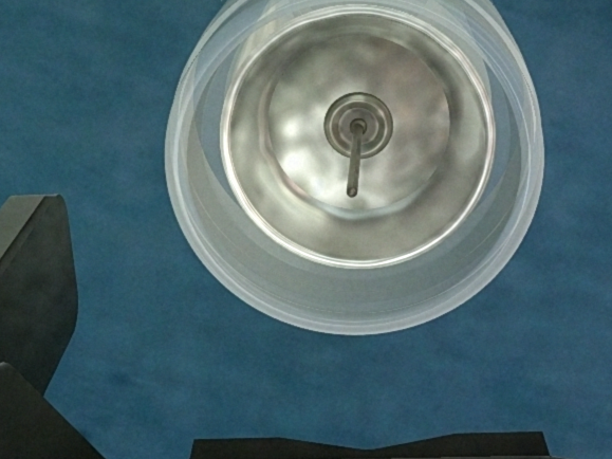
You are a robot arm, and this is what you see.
Relative to where the gripper currently aims, the small silver bowl lies 0.5 centimeters to the right and 1.3 centimeters up.
Lining up the fingers on the point at (338, 63) means moving them 0.3 centimeters to the left and 1.7 centimeters up.
Straight-line range from the fingertips to the point at (391, 123): 3.1 centimeters.
